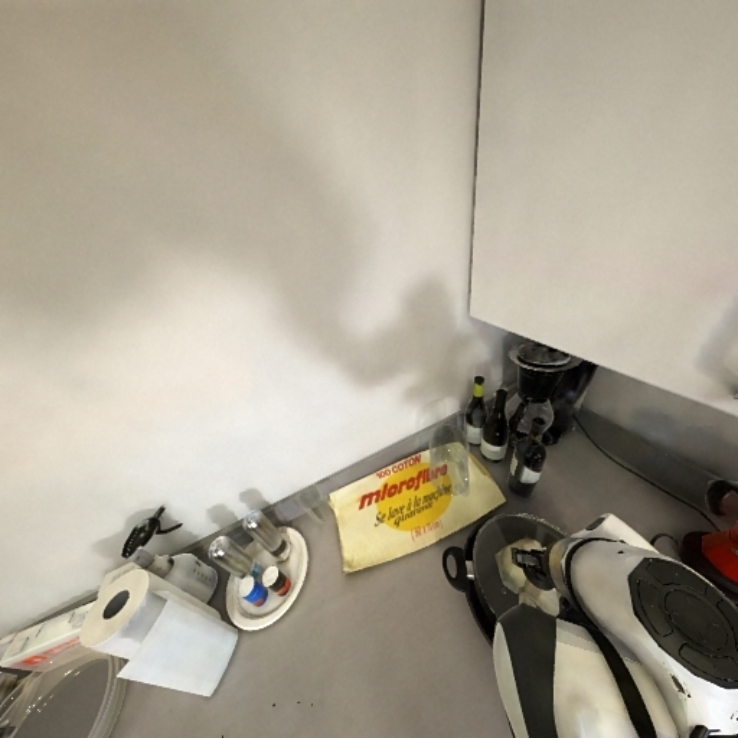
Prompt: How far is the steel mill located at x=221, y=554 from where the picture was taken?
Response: 565 mm

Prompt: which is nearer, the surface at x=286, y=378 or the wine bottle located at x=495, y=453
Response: the surface at x=286, y=378

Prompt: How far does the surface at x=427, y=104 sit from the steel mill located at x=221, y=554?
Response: 1043 mm

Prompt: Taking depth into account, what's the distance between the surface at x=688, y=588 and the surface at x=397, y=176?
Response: 668 mm

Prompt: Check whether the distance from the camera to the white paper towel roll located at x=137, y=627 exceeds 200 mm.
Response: yes

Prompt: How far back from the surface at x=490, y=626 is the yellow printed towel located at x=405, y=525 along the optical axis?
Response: 199 mm

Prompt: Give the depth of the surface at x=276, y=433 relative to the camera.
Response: 651 mm

